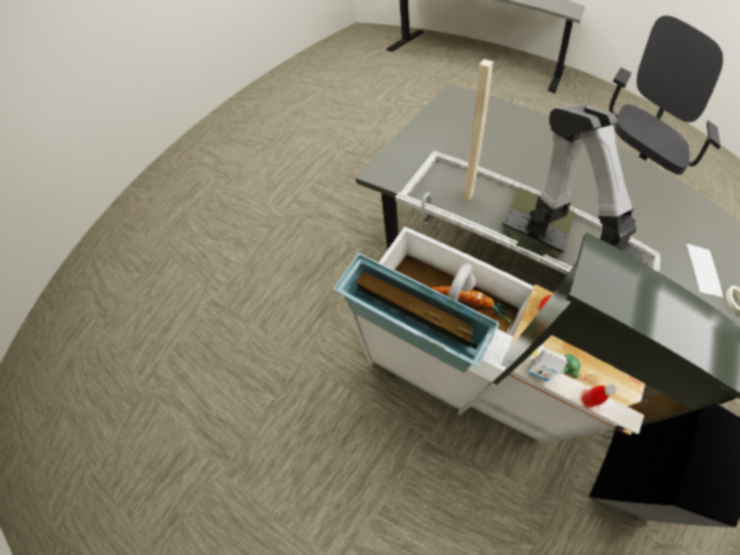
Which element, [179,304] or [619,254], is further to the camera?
[179,304]

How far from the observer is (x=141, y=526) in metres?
0.980

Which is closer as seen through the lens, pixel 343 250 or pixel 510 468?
pixel 510 468

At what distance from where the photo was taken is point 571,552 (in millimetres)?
811

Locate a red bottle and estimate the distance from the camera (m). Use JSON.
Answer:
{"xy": [593, 396], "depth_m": 0.494}

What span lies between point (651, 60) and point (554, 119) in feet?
5.062

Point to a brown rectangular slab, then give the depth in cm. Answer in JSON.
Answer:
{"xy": [386, 291], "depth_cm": 66.5}

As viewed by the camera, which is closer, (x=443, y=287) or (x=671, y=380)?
(x=671, y=380)

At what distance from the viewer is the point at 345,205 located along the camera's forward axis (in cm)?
176.1

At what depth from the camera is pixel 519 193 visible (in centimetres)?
96.2

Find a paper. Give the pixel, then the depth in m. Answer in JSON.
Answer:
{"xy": [702, 271], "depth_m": 0.761}

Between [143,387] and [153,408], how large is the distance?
13.0 cm

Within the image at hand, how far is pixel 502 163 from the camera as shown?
1.068 m

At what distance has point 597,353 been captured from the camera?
425 millimetres

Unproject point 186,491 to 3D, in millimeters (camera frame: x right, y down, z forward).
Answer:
(-785, 918, 1080)

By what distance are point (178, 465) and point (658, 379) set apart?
64.66 inches

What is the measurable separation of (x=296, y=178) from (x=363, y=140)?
0.509 meters

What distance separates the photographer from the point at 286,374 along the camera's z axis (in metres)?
1.328

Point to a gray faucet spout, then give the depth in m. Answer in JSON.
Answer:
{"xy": [460, 280], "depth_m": 0.603}

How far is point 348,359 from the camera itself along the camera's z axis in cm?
133.7

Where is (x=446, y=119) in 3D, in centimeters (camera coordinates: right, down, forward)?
(31.0, -63.6, 122.4)
